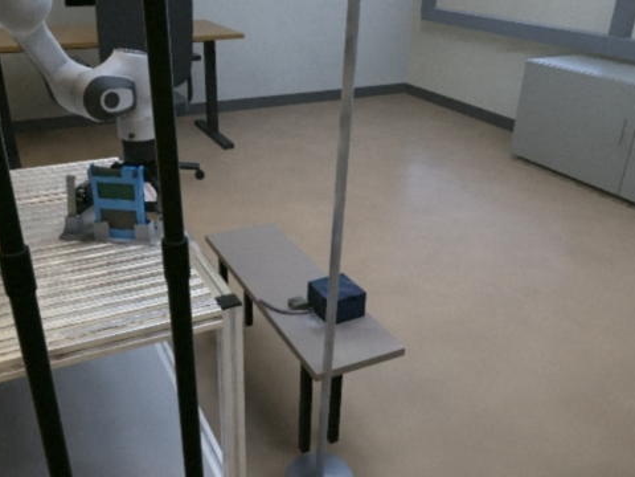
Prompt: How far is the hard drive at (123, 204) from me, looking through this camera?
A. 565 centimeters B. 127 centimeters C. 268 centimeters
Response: B

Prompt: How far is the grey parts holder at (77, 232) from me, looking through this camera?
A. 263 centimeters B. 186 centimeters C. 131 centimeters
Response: C

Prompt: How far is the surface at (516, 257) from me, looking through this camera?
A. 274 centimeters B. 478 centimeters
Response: A

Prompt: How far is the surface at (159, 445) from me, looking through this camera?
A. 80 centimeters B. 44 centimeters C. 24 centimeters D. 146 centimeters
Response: D

